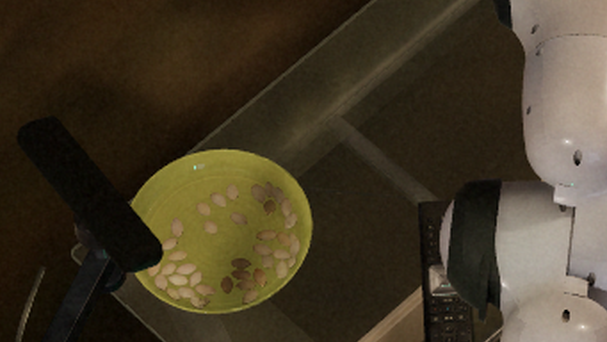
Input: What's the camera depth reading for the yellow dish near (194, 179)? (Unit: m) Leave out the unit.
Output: 4.57
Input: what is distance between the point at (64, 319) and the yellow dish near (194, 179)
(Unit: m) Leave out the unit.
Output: 0.57
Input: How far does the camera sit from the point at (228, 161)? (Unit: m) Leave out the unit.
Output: 4.56
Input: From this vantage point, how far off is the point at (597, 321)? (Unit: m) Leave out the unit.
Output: 3.77
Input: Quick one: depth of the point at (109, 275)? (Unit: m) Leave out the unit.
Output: 4.07
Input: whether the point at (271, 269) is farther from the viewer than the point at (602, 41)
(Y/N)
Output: Y
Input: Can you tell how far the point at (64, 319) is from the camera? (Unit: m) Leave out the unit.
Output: 4.02
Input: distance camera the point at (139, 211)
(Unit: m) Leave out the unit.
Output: 4.54
